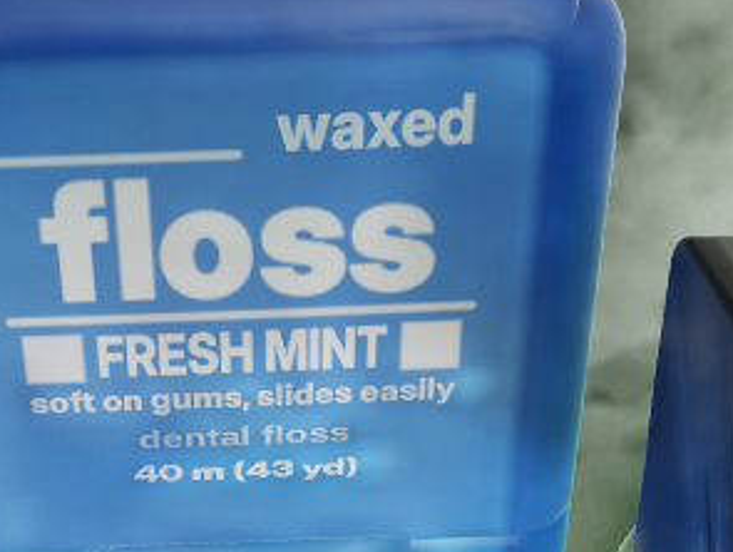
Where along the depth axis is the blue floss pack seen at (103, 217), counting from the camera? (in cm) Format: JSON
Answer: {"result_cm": 8.3}
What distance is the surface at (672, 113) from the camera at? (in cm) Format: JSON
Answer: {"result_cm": 10.6}
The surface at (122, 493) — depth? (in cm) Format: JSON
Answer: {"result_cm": 9.4}
